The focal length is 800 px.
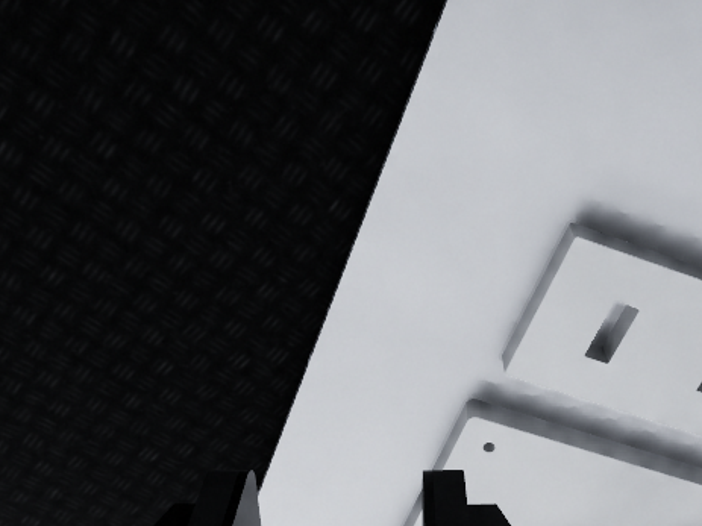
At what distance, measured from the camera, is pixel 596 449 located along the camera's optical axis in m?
0.241

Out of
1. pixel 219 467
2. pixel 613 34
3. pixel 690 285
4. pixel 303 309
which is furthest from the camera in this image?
pixel 219 467

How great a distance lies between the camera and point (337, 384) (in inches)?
9.61

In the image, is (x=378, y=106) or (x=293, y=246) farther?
(x=293, y=246)

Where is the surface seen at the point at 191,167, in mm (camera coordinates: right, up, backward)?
(-43, 26, -220)

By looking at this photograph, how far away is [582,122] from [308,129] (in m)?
0.072

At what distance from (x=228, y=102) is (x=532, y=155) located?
0.265ft

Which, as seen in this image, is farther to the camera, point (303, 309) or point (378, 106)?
point (303, 309)

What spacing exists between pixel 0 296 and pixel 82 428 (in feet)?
0.169

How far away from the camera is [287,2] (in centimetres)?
19.7

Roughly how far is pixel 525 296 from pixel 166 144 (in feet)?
0.353

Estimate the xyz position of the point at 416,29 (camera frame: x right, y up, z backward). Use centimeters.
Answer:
(1.6, 5.9, -19.8)

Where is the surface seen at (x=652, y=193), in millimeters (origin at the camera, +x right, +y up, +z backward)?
(81, 19, -207)

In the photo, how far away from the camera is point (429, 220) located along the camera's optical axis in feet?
0.708

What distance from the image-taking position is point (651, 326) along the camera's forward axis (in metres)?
0.217

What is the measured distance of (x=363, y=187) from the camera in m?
0.219

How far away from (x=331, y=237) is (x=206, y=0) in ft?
0.232

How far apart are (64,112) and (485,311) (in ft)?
0.415

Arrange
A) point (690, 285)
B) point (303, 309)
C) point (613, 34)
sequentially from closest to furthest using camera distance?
1. point (613, 34)
2. point (690, 285)
3. point (303, 309)

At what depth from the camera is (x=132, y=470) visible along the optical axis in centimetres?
27.5

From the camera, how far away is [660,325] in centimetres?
21.6

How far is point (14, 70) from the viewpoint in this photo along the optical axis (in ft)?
0.694
